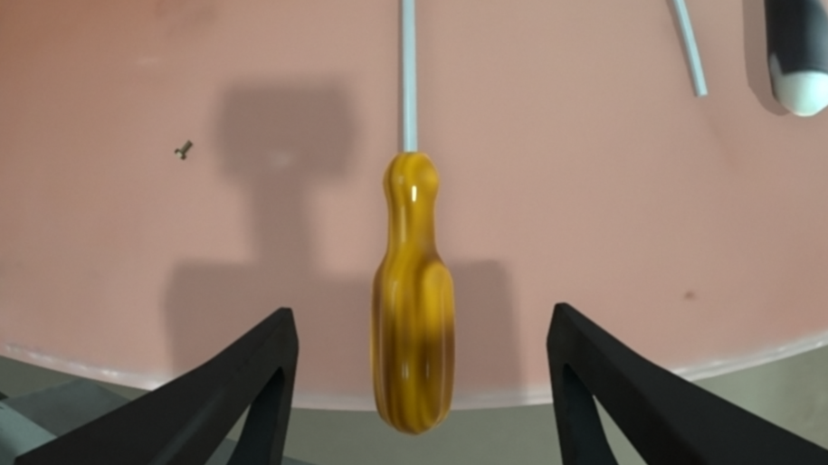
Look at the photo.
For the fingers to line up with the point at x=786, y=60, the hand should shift 138 mm right.
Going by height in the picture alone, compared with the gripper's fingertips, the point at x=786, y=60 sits higher.
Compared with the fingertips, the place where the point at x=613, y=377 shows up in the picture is lower.
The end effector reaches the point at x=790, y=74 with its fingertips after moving 138 mm right, 57 mm up and 56 mm forward.
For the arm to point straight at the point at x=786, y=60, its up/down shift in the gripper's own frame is 62 mm up.
